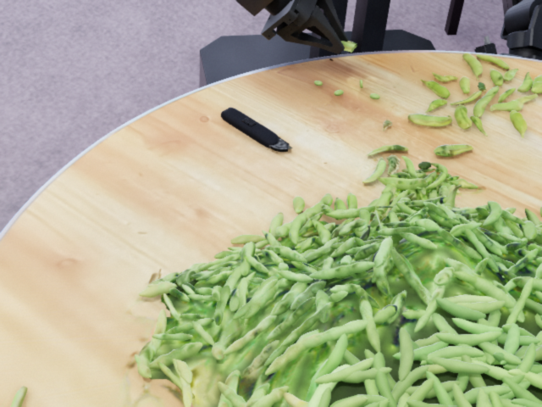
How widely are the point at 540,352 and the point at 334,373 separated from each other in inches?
7.01

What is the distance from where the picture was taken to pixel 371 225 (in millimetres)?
966

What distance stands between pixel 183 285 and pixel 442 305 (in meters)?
0.265

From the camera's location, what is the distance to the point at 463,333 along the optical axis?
80.3 cm

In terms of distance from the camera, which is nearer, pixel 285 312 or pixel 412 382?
pixel 412 382

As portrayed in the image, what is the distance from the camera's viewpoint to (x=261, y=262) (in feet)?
3.110

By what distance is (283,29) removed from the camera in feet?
3.836

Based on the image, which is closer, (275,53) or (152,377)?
(152,377)

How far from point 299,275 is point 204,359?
4.79 inches

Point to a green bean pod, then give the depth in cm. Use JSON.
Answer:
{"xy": [517, 125], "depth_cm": 117.8}

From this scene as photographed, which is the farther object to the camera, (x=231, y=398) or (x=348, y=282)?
(x=348, y=282)

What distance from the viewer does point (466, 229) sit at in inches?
34.62

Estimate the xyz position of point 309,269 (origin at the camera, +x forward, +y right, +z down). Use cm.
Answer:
(90.5, 3.9, 6.6)

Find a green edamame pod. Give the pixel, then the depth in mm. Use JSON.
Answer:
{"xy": [450, 150], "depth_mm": 1122}

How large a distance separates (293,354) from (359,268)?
0.106m

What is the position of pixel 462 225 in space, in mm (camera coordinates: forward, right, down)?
(882, 189, 22)

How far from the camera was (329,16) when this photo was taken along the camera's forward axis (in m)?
1.177

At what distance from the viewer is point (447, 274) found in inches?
32.80

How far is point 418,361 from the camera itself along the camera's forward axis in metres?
0.785

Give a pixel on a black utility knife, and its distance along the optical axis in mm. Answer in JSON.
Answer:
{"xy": [276, 144], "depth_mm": 1112}
